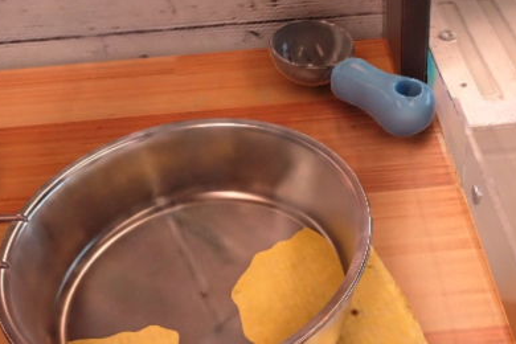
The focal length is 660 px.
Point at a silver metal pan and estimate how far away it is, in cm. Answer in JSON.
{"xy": [185, 189], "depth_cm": 22.3}
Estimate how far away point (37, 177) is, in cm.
24.8
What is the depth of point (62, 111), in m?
0.282
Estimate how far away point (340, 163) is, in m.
0.191
